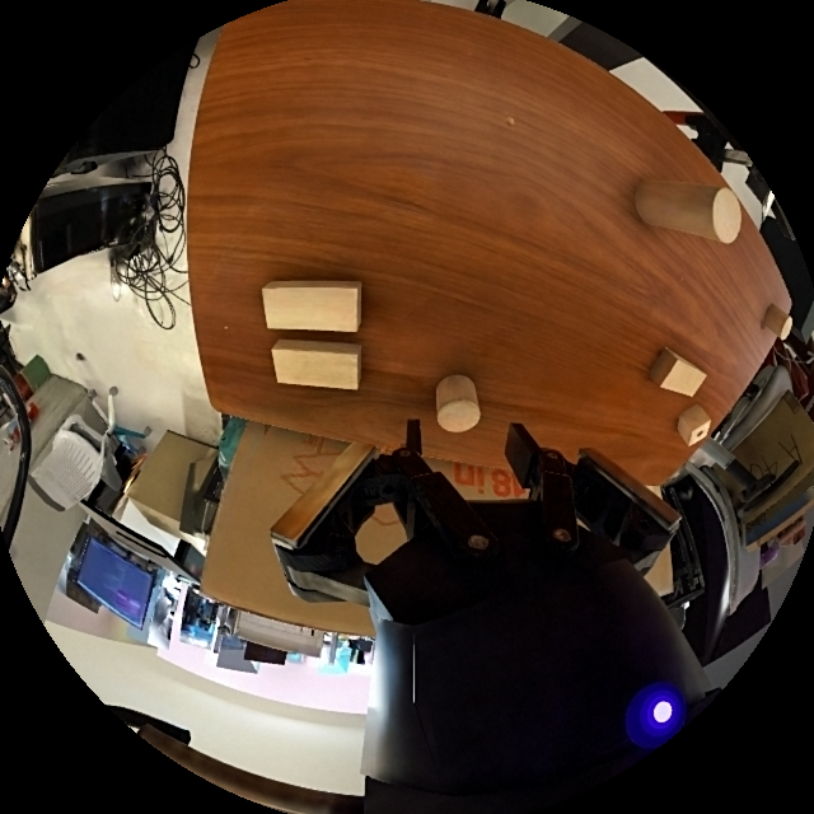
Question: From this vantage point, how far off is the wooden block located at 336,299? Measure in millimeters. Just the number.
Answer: 157

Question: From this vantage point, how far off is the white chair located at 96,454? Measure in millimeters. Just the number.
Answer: 968

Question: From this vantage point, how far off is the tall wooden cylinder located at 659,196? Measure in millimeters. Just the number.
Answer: 90

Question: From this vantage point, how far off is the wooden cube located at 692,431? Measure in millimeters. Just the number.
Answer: 200

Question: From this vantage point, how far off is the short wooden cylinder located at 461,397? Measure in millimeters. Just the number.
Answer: 186

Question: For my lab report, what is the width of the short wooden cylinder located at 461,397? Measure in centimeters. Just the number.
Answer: 2.8

